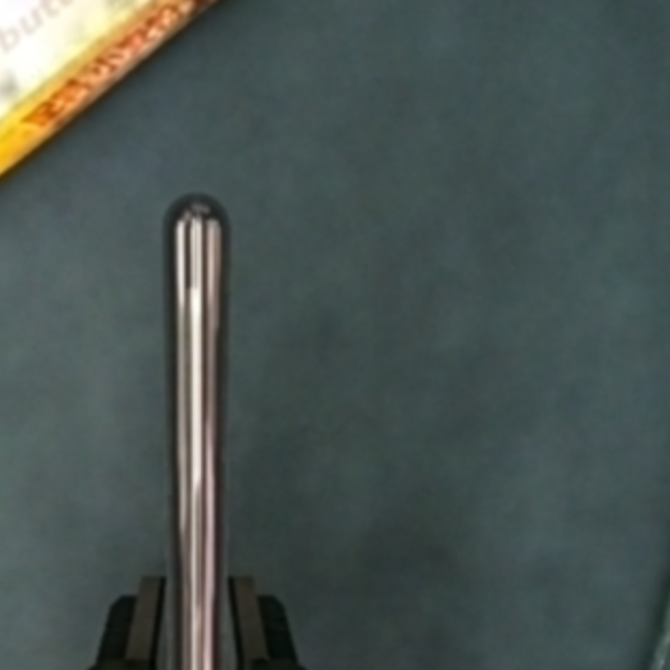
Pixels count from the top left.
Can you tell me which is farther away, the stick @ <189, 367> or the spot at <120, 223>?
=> In terms of distance to the camera, between the stick @ <189, 367> and the spot at <120, 223> the larger belongs to the spot at <120, 223>.
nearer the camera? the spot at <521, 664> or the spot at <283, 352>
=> Between the spot at <521, 664> and the spot at <283, 352>, the one closer to the camera is the spot at <283, 352>.
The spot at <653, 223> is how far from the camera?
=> In camera coordinates, the spot at <653, 223> has a depth of 7.6 inches.
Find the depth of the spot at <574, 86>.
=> The camera sees the spot at <574, 86> at a depth of 7.3 inches.
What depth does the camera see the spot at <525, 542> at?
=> From the lens, the spot at <525, 542> is about 7.9 inches away.
